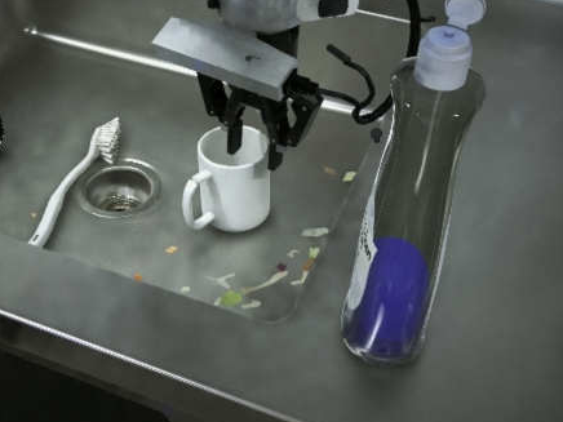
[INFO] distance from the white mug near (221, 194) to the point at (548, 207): 35.4 centimeters
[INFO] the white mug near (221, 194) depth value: 89.2 centimeters
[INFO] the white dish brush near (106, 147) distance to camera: 102.7 centimeters
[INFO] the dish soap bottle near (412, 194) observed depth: 47.4 centimeters
